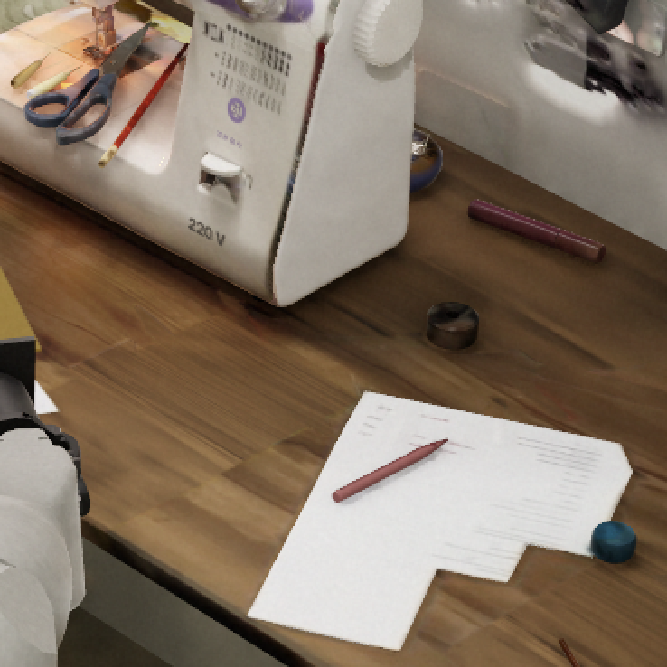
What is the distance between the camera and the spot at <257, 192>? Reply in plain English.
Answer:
Depth: 9.4 ft.
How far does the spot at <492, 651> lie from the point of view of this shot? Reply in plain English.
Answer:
About 8.5 ft from the camera.
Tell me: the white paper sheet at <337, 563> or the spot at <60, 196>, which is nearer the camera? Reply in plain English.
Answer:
The white paper sheet at <337, 563>, I think.
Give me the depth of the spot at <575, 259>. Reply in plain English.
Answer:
About 9.9 ft from the camera.
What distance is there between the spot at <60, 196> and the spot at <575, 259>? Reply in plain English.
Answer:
Somewhere around 1.4 ft.
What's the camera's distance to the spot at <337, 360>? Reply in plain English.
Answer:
The spot at <337, 360> sits about 9.4 ft away.
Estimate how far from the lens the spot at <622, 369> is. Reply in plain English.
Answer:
About 9.5 ft.
